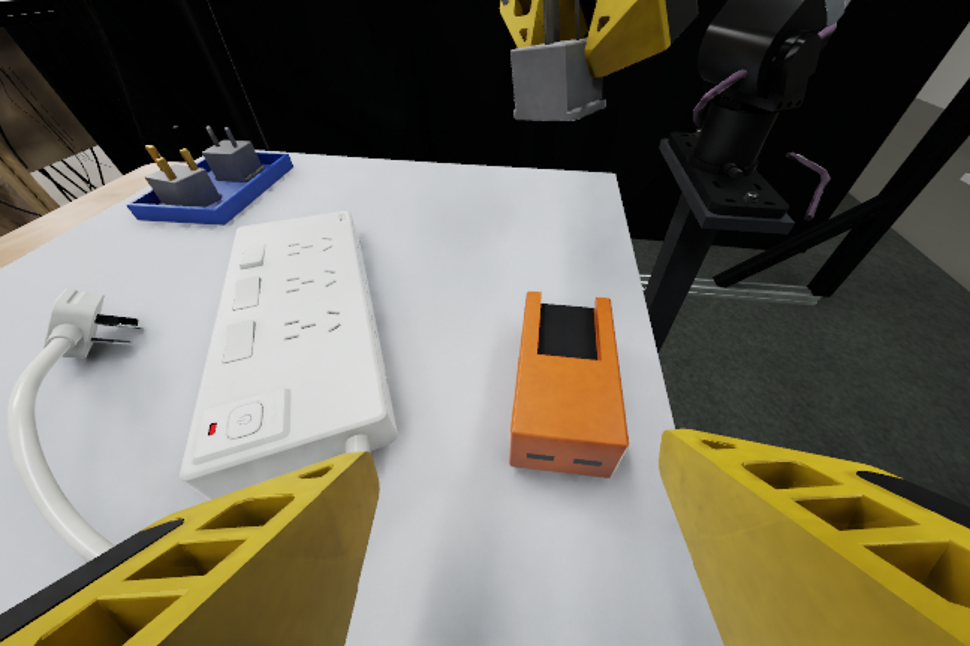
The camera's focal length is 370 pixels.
the spot at (174, 296) left-right offset from the fingertips (centimetres; positive means right): -24
left or right from the jaws to the white power strip seen at (267, 413): left
the spot at (244, 292) L-R distance from jaws (centimetres; positive means right): -17
TCP approach offset of the white power strip seen at (267, 413) (centimetres): 7
